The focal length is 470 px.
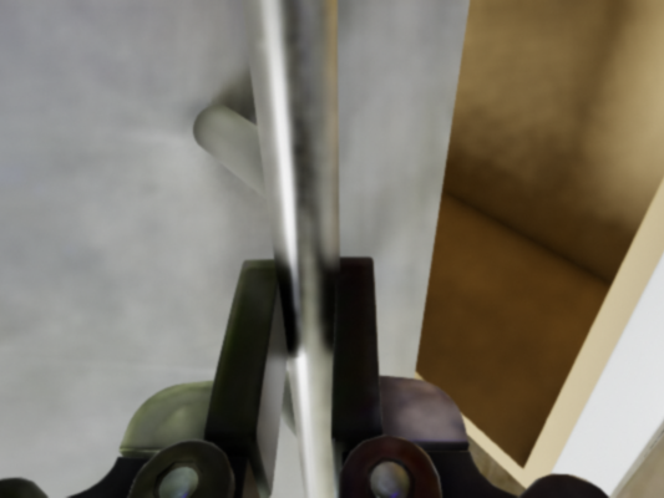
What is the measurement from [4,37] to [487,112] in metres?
0.386

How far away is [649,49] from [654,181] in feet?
0.279

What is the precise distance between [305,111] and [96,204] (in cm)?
4.9

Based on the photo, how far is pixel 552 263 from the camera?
39.0cm

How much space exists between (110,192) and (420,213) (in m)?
0.097

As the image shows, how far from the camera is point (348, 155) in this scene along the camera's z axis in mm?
121

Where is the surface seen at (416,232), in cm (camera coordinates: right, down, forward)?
(2.9, -0.6, 16.0)

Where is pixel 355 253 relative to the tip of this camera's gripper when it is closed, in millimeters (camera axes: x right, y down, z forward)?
(11, -7, 47)

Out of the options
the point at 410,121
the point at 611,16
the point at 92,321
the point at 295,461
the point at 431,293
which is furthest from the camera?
the point at 431,293

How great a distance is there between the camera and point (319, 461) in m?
0.121

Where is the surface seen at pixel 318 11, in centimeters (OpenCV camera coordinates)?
(-0.2, -2.8, 5.5)

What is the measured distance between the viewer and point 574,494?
52 mm

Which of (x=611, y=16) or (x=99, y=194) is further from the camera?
(x=611, y=16)

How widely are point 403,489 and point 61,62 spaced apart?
0.255 feet

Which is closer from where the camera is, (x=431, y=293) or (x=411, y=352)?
(x=411, y=352)

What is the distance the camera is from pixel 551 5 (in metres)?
0.322

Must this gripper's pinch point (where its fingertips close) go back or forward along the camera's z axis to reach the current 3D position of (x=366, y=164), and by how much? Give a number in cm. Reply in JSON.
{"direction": "forward", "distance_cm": 3.1}

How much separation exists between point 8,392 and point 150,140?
5.9 centimetres

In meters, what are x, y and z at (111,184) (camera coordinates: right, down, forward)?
(-0.041, -0.012, 0.088)

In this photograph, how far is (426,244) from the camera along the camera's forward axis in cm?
16.8

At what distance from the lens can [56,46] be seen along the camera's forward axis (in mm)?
72

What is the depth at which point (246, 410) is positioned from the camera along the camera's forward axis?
0.066 metres

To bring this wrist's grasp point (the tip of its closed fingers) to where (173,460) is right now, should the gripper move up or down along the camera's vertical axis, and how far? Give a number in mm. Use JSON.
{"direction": "down", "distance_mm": 17}

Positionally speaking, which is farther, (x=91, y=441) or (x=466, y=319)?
(x=466, y=319)

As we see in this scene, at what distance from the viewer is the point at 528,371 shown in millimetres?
306

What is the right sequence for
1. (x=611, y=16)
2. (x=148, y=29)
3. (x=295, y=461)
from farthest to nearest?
(x=611, y=16)
(x=295, y=461)
(x=148, y=29)

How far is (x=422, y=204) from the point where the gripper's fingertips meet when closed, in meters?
0.070
